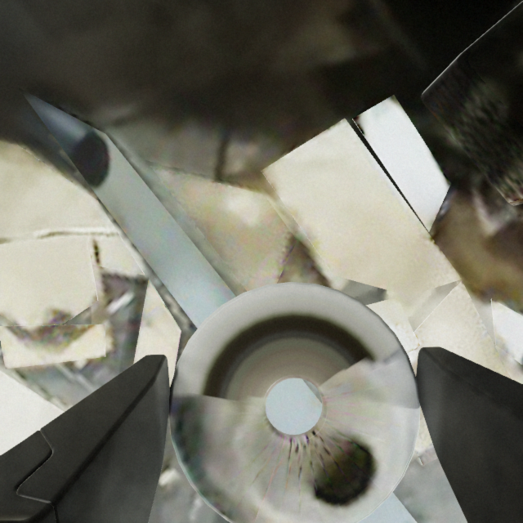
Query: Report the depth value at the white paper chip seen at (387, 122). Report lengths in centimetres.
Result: 19.9
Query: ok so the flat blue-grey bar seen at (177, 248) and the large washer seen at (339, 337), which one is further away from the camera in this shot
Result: flat blue-grey bar
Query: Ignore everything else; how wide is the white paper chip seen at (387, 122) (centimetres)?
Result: 1.6
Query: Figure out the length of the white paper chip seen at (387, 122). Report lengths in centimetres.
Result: 4.5
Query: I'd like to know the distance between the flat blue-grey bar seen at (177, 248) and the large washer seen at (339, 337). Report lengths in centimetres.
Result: 10.6
